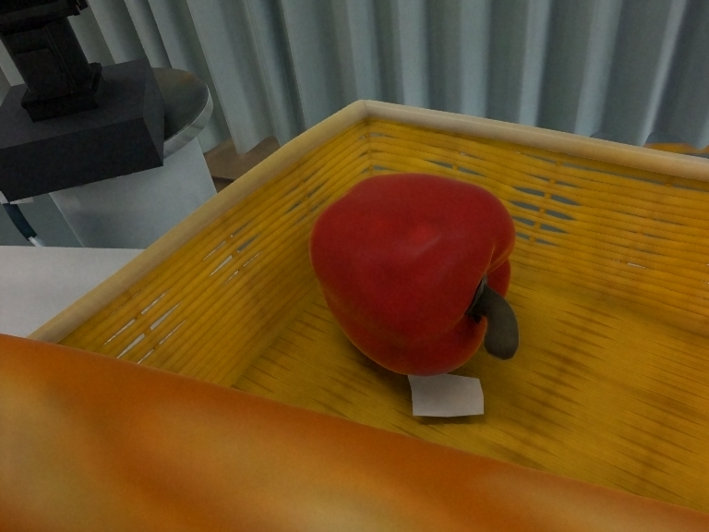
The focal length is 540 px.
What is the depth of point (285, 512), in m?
0.116
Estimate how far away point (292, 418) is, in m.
0.133
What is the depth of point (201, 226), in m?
0.208
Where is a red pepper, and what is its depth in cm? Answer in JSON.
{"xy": [414, 251], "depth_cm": 16.3}
